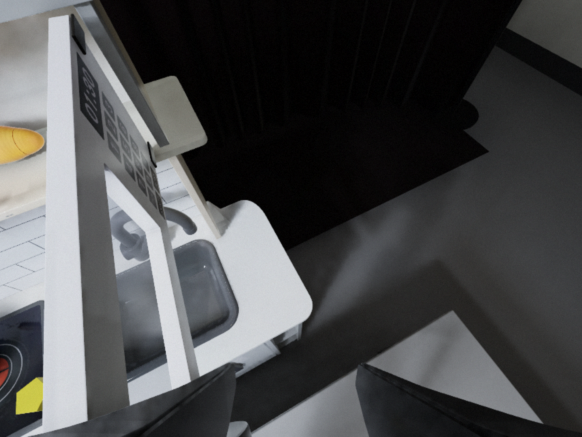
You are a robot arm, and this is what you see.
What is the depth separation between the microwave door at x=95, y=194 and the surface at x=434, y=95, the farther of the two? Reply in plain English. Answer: I'd say 1.283 m.
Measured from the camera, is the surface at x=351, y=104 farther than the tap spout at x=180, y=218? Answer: yes
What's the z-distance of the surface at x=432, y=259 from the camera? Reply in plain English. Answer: The depth is 1.070 m.
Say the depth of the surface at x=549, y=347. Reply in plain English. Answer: About 0.913 m from the camera.
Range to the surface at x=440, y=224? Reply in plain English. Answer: Looks like 1.145 m.
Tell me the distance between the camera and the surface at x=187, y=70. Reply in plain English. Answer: Depth: 1.028 m.
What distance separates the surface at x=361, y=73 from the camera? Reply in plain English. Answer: Approximately 1.364 m.
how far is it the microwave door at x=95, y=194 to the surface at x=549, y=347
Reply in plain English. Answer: My estimate is 1.303 m.
